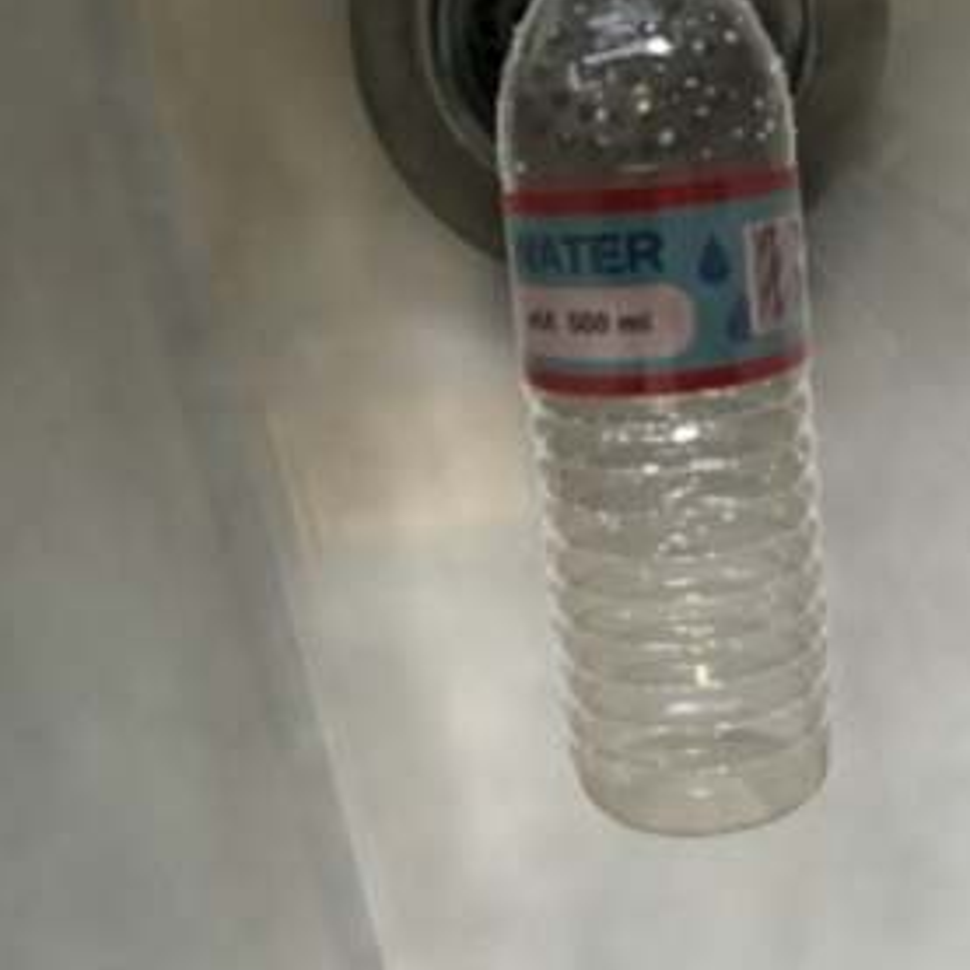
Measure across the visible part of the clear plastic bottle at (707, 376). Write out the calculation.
True size ≈ 5.8 cm
Edge pixels: (525, 391), (808, 368)
Size in the image = √((808 - 525)² + (391 - 368)²) = 284 px
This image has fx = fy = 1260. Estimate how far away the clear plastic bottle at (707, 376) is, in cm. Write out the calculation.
Distance from the camera = focal length × true size / size in the image = 1260 × 5.8 / 284 = 25.7 cm
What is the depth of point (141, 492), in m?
0.26
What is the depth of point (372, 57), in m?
0.28
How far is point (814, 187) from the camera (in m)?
0.29
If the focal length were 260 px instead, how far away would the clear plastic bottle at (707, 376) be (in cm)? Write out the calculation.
Distance from the camera = focal length × true size / size in the image = 260 × 5.8 / 284 = 5.3 cm
